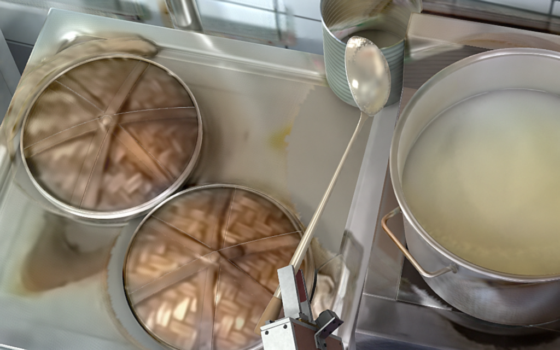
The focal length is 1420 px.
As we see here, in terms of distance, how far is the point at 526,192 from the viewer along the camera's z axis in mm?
1983

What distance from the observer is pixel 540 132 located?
2026mm

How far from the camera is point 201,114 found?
2.31m

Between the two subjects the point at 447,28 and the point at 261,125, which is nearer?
the point at 447,28

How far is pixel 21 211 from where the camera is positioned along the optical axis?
2.25 metres

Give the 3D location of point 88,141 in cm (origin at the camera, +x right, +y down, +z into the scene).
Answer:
(-30.1, -5.2, 222.8)

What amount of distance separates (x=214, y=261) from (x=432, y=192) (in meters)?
0.35

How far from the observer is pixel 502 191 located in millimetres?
1987

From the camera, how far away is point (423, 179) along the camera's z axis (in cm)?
200.4

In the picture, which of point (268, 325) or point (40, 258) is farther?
point (40, 258)

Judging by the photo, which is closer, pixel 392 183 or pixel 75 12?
pixel 392 183

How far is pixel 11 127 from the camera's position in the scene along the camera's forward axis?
7.553 feet

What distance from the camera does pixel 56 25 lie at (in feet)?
7.86

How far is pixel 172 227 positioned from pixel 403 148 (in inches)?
15.65

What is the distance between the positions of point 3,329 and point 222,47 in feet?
1.93

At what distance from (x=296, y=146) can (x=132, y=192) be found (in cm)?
27.4

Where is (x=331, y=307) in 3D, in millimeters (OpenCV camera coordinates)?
(77, 198, 2121)
